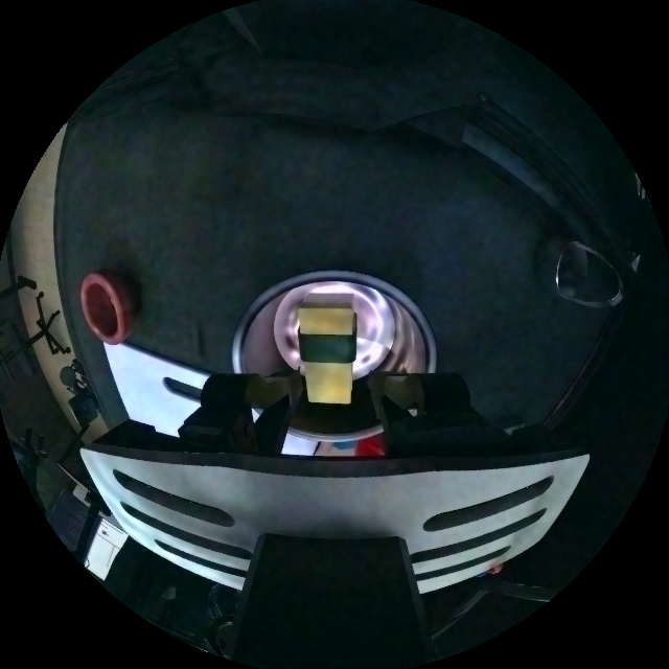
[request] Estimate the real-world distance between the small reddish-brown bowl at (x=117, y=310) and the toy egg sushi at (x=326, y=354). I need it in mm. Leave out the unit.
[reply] 170
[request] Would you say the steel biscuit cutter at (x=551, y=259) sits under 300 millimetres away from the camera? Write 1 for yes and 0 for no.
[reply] 1
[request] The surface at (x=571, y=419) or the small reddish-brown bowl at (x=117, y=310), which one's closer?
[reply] small reddish-brown bowl at (x=117, y=310)
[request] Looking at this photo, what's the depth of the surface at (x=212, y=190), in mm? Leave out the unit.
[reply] 128
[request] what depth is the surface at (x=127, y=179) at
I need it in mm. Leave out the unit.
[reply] 112
